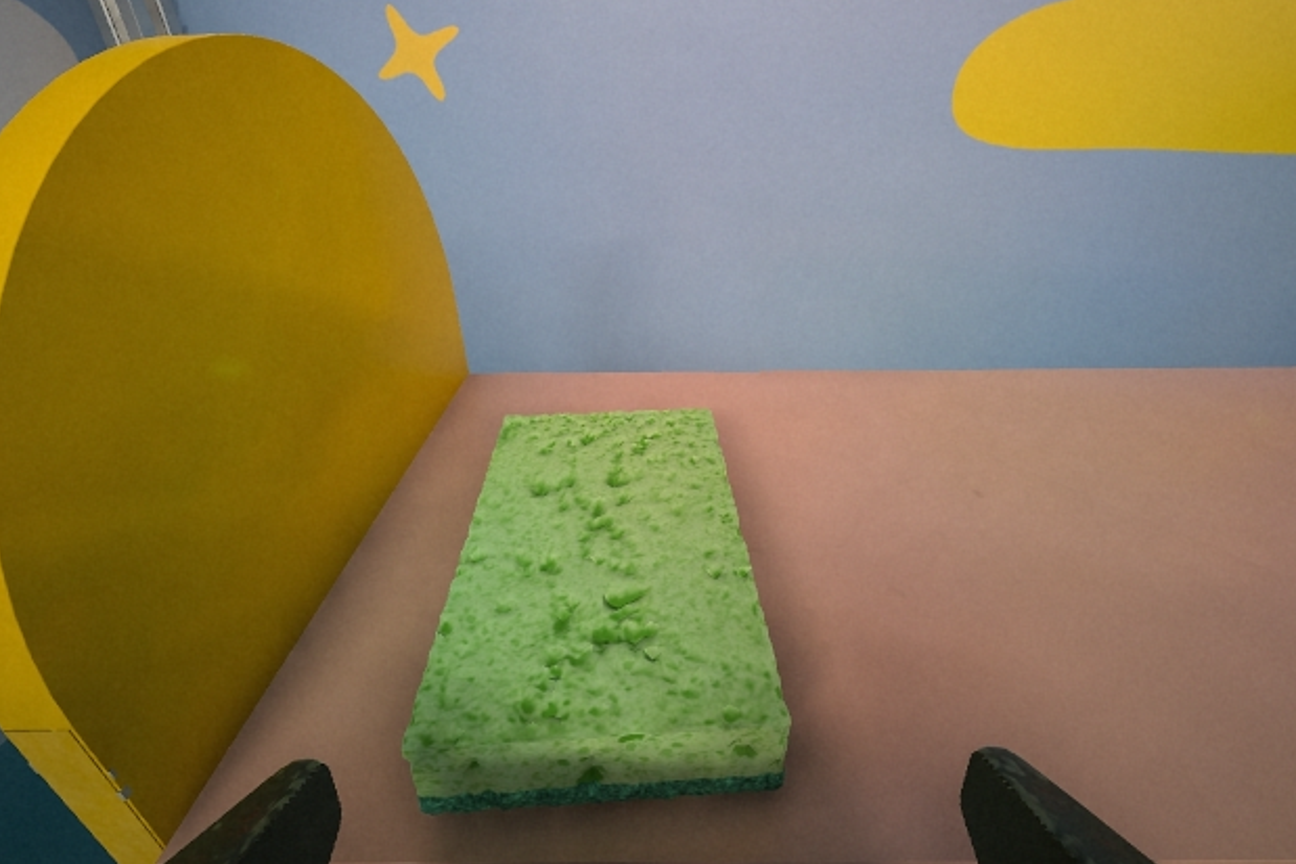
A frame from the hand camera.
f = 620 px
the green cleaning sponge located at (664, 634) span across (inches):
2.7
